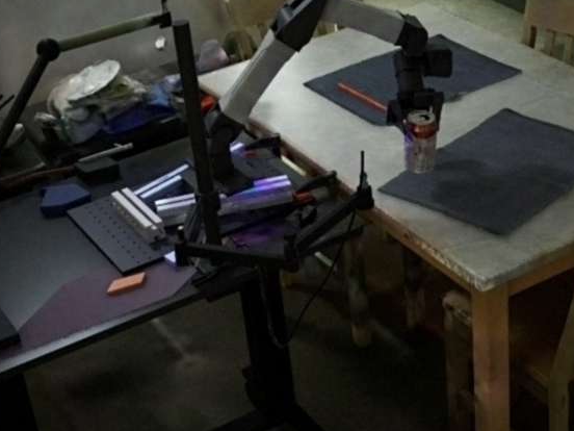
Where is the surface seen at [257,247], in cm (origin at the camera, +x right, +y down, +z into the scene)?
(-6.0, 6.4, 251.4)

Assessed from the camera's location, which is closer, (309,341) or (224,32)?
(309,341)

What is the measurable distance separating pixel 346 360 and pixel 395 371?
14.2 cm

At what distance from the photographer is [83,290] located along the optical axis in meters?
2.437

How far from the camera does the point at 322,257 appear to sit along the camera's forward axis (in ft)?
11.264

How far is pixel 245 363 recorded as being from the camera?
11.115 ft

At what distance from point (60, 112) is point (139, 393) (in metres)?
0.871

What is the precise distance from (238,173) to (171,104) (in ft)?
3.805

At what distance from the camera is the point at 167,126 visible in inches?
145.76

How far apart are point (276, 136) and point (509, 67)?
0.645 m

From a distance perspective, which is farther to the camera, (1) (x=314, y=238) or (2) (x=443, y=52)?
(2) (x=443, y=52)

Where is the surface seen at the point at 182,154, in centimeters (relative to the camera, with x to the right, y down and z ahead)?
(-24.3, -14.2, 289.4)

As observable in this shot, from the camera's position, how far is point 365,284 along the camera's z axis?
3.301m

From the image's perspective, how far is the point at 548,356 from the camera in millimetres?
2564

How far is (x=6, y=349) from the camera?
90.38 inches

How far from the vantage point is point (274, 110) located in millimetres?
2996

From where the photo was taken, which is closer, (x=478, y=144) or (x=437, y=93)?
(x=437, y=93)

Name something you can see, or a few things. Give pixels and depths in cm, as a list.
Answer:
- purple sheet (69, 313): 237.4 cm
- placemat (507, 167): 264.2 cm
